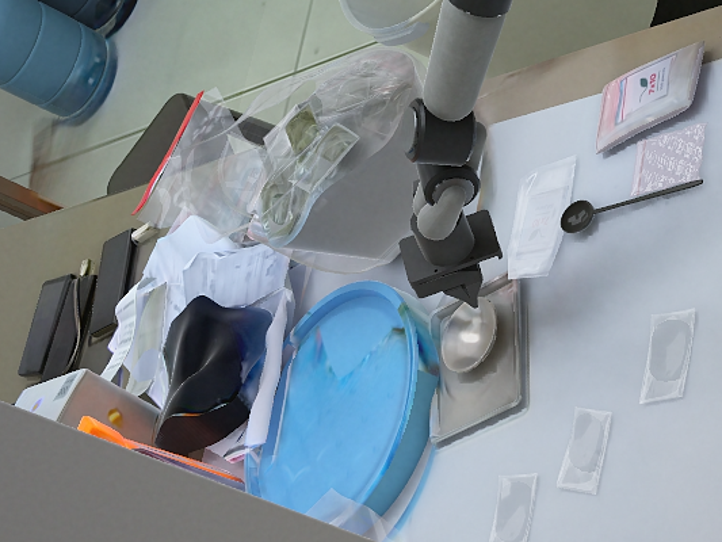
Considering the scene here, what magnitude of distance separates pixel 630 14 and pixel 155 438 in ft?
2.81

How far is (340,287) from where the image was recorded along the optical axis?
2.20 m

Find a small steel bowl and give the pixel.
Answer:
(463,342)

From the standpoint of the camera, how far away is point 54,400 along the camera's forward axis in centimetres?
235.7

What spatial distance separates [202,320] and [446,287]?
551mm

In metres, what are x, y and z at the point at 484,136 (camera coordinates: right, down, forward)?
(0.122, -0.133, 1.762)

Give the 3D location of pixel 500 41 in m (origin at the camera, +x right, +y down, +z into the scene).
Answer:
(0.181, -0.298, 2.312)

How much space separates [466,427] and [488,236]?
0.742ft

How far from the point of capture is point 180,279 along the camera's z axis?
2.51m

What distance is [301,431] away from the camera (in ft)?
7.11

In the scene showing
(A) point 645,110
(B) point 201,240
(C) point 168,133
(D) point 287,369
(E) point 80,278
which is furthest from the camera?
(C) point 168,133

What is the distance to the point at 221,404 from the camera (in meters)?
2.25

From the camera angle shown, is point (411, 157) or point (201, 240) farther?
point (201, 240)

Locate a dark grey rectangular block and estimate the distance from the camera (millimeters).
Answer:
[113,256], 2713 millimeters

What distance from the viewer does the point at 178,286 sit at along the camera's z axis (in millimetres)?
2512

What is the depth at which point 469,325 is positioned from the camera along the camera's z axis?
79.53 inches

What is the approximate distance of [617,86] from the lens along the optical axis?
1.96 meters

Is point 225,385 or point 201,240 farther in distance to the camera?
point 201,240

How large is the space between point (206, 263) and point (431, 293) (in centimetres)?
60.8
